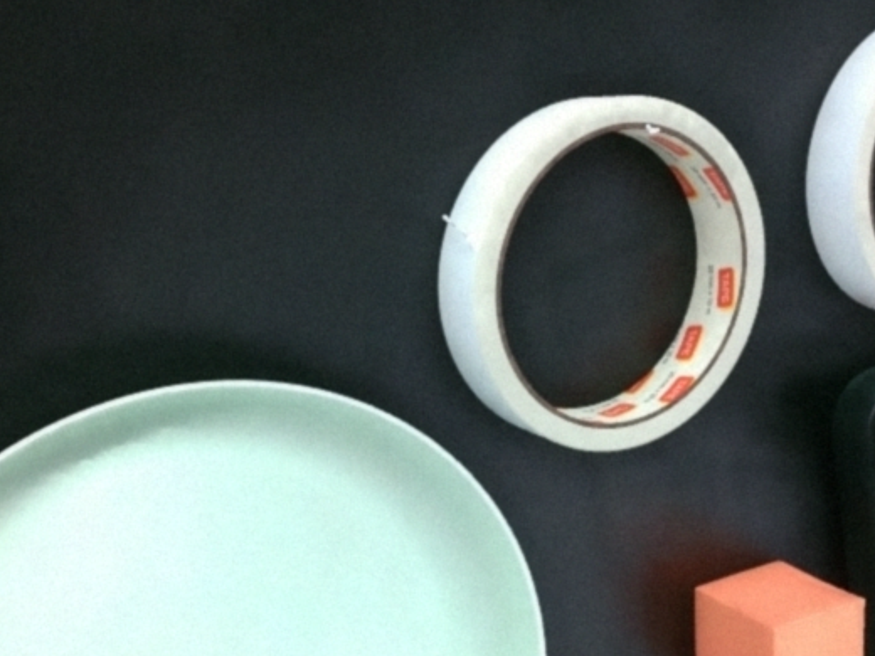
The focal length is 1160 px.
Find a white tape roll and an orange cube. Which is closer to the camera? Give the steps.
White tape roll: at (478, 249), depth ≈ 28.0 cm
Orange cube: at (768, 655), depth ≈ 33.6 cm
Compare the depths: 28.0 < 33.6
Closer: white tape roll
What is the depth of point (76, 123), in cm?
25.3
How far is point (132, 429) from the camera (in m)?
0.27
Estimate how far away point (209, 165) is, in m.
0.27
